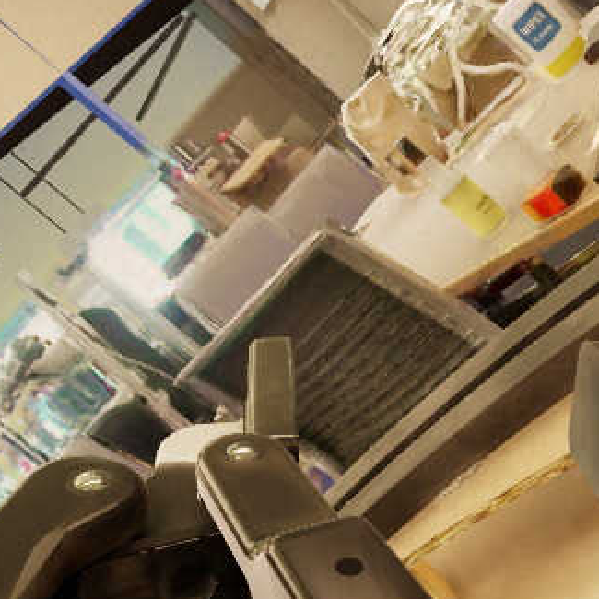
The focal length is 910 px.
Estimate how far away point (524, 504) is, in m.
0.489
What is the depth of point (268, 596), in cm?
9.0
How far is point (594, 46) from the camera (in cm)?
188.3
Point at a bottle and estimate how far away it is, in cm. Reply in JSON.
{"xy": [441, 181], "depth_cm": 163.2}
